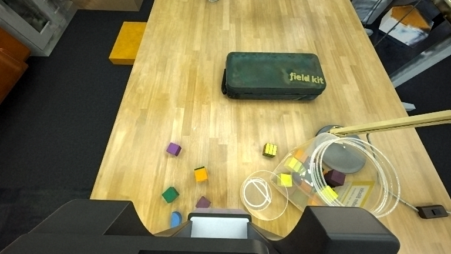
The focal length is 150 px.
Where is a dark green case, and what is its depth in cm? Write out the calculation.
Pixel: (242, 71)
Endpoints: (223, 75), (324, 76)
Size in the image = √((324 - 223)² + (76 - 75)²) = 101 px
True size ≈ 29.7 cm
Distance from the camera = focal length · true size / size in the image = 150 · 29.7 / 101 = 44.1 cm
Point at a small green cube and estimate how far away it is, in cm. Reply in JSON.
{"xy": [171, 192], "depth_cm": 35.9}
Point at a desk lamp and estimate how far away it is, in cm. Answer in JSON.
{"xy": [437, 117], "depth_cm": 26.1}
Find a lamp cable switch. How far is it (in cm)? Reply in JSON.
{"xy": [422, 210], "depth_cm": 36.6}
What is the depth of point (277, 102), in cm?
49.3
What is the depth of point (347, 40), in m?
0.61
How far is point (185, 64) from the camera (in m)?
0.54
